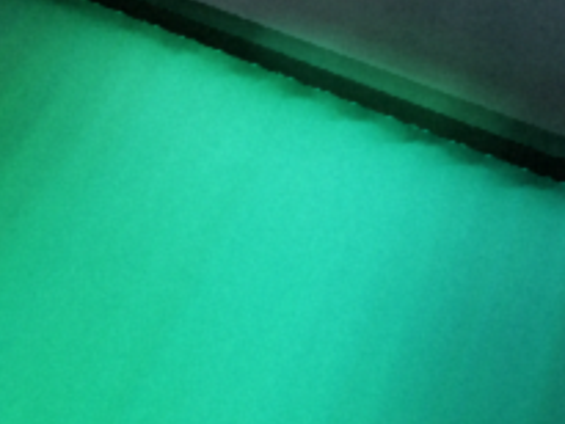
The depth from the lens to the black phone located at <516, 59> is 25.3cm.
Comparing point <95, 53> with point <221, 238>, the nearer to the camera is point <221, 238>.
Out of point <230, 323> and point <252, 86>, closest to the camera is point <230, 323>.
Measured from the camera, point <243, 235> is 23.8cm away.
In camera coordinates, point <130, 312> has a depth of 22.7cm.
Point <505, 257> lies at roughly 23.0cm from the camera.
